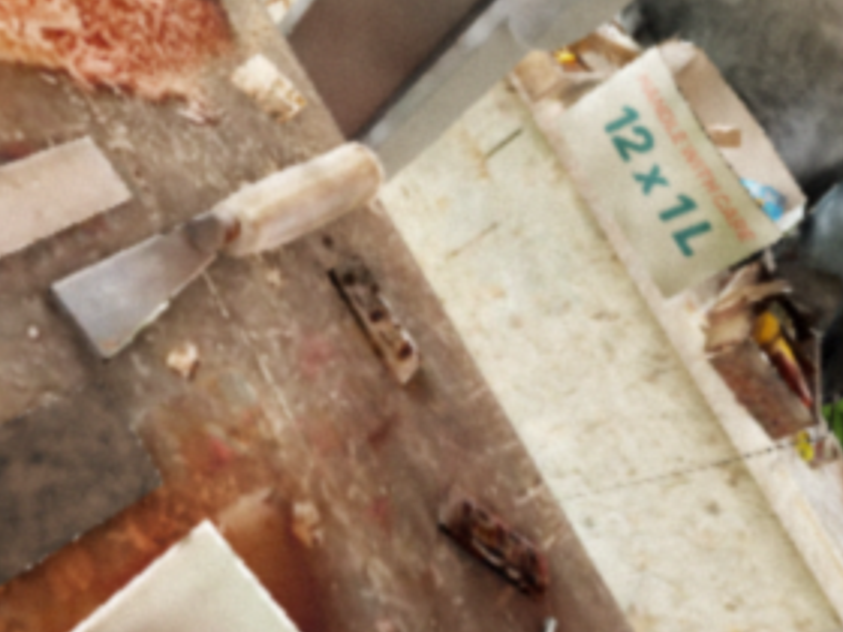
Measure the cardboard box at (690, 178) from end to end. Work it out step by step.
Physical span: about 36.3 cm
Opposite edges: (622, 69), (740, 258)
Apparent span = sqrt((740 - 622)^2 + (258 - 69)^2) = 223 px
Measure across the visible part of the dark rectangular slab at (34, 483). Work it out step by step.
Physical span: about 5.2 cm
Opposite edges: (0, 424), (69, 543)
Apparent span = sqrt((69 - 0)^2 + (543 - 424)^2) = 138 px
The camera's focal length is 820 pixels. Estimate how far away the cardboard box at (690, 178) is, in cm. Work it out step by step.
Depth = focal length * physical span / apparent span = 820 * 36.3 / 223 = 133.5 cm
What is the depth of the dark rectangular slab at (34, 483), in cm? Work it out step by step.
Depth = focal length * physical span / apparent span = 820 * 5.2 / 138 = 30.9 cm
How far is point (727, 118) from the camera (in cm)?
159.8
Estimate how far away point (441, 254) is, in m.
1.83
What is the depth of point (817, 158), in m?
1.52
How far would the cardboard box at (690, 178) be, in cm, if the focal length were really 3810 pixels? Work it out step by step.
Depth = focal length * physical span / apparent span = 3810 * 36.3 / 223 = 620.2 cm
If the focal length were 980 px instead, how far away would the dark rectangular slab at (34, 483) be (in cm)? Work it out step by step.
Depth = focal length * physical span / apparent span = 980 * 5.2 / 138 = 36.9 cm
